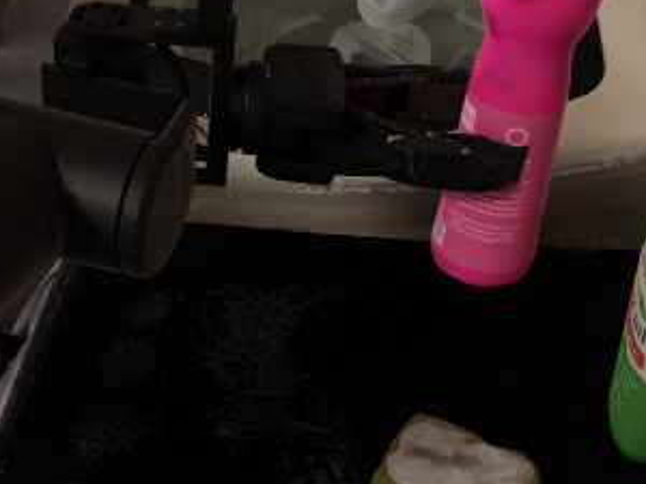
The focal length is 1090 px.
Input: In this image, is the surface at (x=395, y=175) over 1 m away from the camera?
Output: no
Input: In this image, is the surface at (x=156, y=168) over 0.9 m away from the camera?
Output: no
Input: In this image, is the surface at (x=360, y=9) over 0.4 m away from the camera?
Output: yes
Input: In this image, is the surface at (x=354, y=435) over 2 m away from the camera?
Output: no
Input: In this image, is the surface at (x=67, y=143) over 0.3 m away from the camera?
Output: yes
Input: In this image, is the surface at (x=608, y=390) over 2 m away from the camera?
Output: no
Input: what depth is the surface at (x=619, y=446) at
Roughly is fine. Tell me briefly.
Output: Depth: 0.68 m.
Input: Measure the straight-line distance from the surface at (x=395, y=175) to the surface at (x=360, y=9). Roughly is fine. Tell me briefly.
Output: I get 0.45 m.
